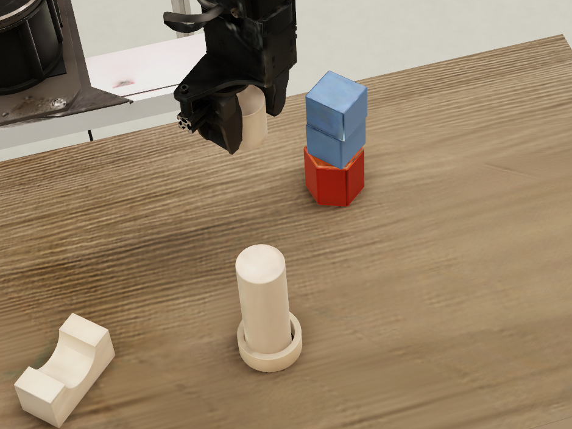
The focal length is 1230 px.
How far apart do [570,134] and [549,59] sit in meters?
0.08

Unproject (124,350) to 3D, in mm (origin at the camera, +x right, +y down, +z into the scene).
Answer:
(-105, 88, 801)

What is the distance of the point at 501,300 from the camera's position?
0.81 m

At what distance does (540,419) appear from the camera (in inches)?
29.64

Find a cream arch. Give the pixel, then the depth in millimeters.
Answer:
(65, 378), 770 millimeters

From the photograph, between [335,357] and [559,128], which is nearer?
[335,357]

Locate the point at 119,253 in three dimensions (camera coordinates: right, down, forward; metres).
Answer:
(-0.115, 0.027, 0.853)

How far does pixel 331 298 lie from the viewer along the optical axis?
0.82 meters

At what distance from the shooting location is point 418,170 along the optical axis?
2.914 ft

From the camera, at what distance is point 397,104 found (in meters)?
0.93

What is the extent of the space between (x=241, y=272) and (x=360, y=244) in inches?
5.73

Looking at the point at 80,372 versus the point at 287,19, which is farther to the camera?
the point at 80,372

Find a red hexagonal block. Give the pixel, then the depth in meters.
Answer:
(319, 171), 0.844 meters

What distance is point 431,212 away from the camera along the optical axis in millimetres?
863

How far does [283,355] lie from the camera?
77.4 centimetres

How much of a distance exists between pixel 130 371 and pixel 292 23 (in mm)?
256

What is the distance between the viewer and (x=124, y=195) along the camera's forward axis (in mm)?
888

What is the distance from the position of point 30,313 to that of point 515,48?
1.393ft

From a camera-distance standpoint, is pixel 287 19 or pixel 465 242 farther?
pixel 465 242

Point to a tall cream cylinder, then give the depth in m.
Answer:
(259, 283), 0.719 m
